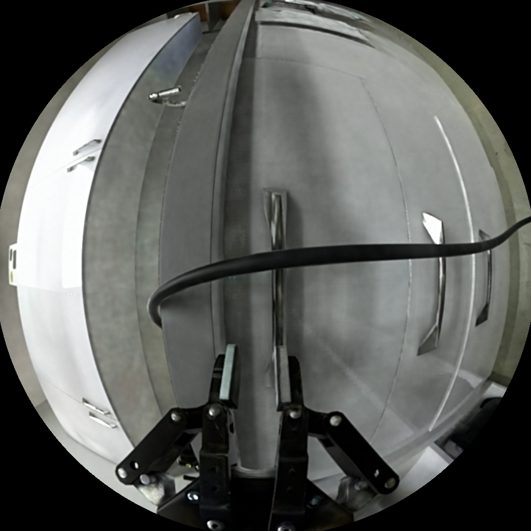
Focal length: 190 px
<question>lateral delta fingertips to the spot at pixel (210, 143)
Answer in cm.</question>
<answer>Roughly 3.7 centimetres to the left for the spot at pixel (210, 143).</answer>
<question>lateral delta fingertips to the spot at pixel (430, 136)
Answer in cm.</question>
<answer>Roughly 28.5 centimetres to the right for the spot at pixel (430, 136).</answer>
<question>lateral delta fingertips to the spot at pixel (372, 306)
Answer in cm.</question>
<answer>Roughly 10.8 centimetres to the right for the spot at pixel (372, 306).</answer>
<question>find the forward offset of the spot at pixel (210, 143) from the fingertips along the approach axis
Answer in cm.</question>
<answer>8.7 centimetres in the pointing direction.</answer>
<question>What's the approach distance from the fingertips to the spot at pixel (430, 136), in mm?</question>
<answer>It's 200 millimetres.</answer>
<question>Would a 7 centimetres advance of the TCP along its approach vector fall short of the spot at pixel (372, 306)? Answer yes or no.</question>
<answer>no</answer>
